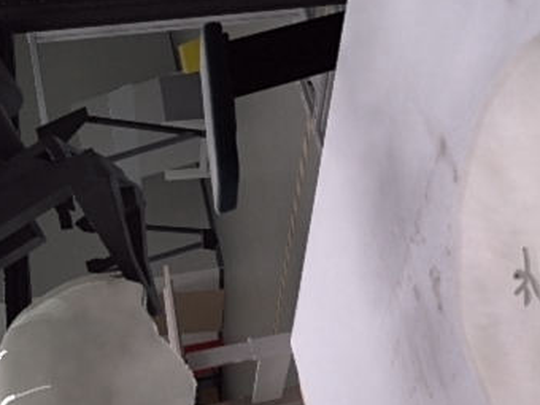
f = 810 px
### whats closer to the camera the office chair @ x=231, y=80 or point x=105, y=207
A: point x=105, y=207
B: the office chair @ x=231, y=80
A

### Work out which of point x=88, y=189 and point x=278, y=5 is closer to the camera.
A: point x=278, y=5
B: point x=88, y=189
B

### What depth would a depth sensor at the camera report for point x=219, y=53?
A: 143.5cm
B: 84.5cm
B

### Find the distance between the office chair @ x=231, y=80 and point x=148, y=386.
A: 73.4cm
B: 51.1cm
B

### How far is point x=194, y=13 from where the picture was taken?
A: 43.8cm
B: 89.7cm
C: 376.0cm
D: 183.7cm
D

### What distance is point x=35, y=231 from the camera at?
A: 45.6cm
B: 21.9cm
A

### is the camera less than 60cm away from point x=148, y=386
A: Yes
B: No
A

